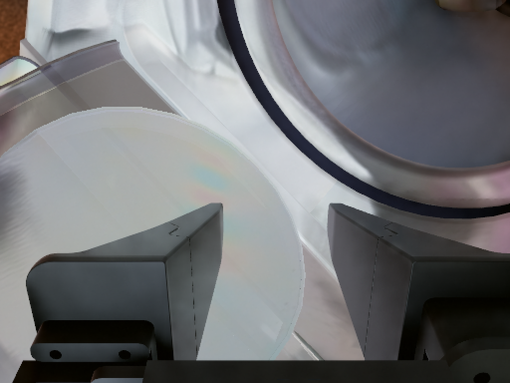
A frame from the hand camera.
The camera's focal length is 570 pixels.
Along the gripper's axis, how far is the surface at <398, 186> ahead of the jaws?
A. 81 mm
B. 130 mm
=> B
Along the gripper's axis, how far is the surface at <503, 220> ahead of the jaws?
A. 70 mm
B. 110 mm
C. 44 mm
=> A
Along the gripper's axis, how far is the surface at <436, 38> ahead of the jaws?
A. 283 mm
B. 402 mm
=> A
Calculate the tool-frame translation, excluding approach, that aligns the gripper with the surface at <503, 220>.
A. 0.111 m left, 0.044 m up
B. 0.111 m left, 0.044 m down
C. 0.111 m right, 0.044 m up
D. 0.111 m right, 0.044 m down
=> D
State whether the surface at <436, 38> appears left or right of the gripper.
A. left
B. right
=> B
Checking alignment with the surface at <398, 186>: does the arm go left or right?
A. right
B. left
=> A
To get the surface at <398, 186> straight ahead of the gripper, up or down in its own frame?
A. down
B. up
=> A
